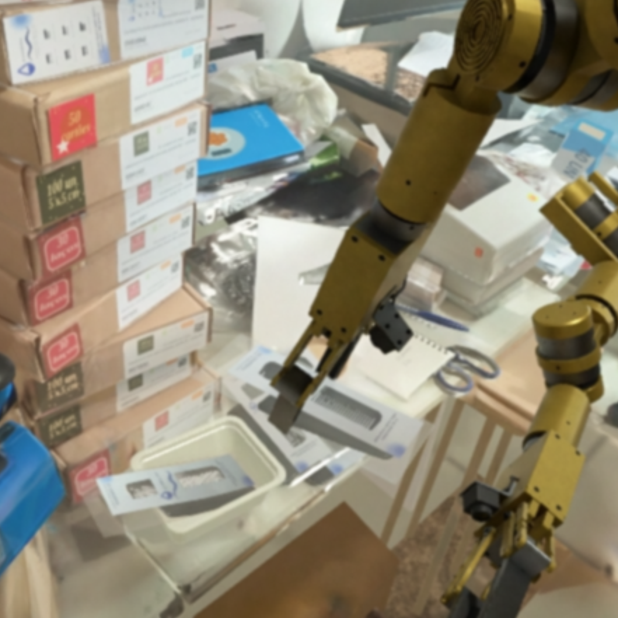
The comb packet located at x=355, y=439 — depth?
around 625 mm
Let me know the depth of the plastic tray located at x=241, y=443.
around 896 mm
Tell me which of the point at x=100, y=84 and the point at x=318, y=136 is more distant from the lens.
the point at x=318, y=136
Using depth, how far is the plastic tray located at x=241, y=443 from the point at x=250, y=126?
around 556 mm
